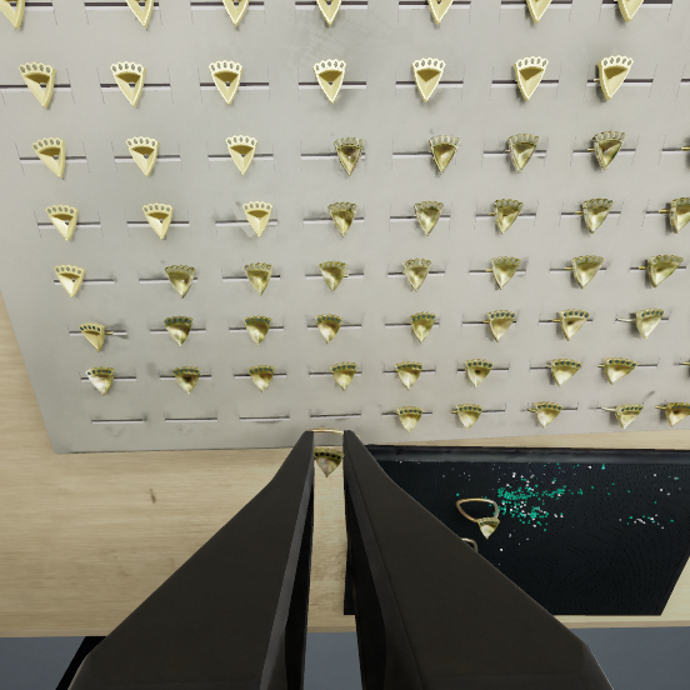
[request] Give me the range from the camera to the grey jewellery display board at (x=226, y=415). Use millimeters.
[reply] 131 mm
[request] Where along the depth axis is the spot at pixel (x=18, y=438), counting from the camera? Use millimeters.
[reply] 143 mm
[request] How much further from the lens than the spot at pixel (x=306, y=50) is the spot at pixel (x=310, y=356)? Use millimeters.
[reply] 36 mm
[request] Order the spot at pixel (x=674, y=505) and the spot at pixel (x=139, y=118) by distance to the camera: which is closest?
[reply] the spot at pixel (x=139, y=118)
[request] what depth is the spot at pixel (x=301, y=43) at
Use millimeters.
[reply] 88 mm
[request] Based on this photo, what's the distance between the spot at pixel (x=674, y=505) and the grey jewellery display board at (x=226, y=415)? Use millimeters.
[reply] 215 mm
